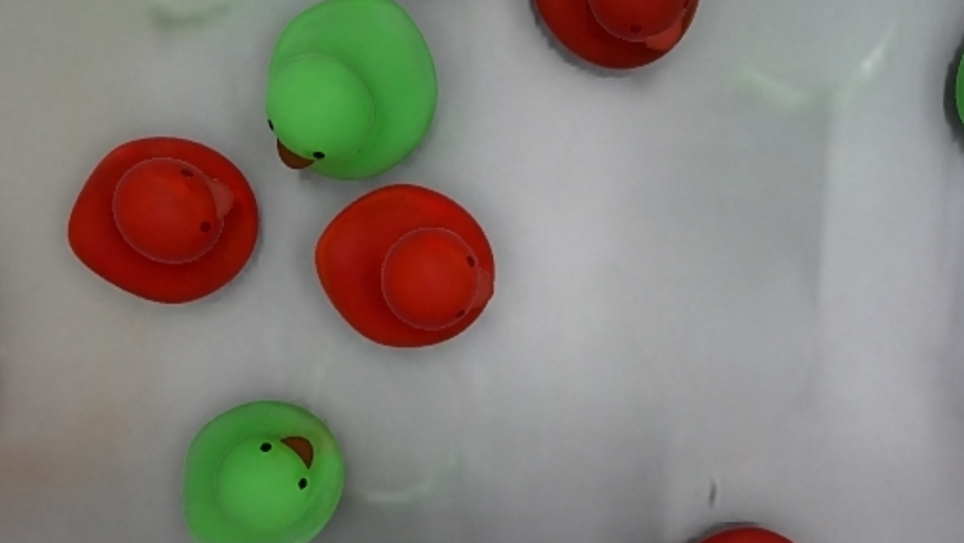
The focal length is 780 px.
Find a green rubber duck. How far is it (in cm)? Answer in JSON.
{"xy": [266, 481], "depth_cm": 21.6}
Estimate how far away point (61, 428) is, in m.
0.256
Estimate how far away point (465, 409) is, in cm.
25.5
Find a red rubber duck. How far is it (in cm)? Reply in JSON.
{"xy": [171, 230], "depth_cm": 20.4}
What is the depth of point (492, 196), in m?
0.243
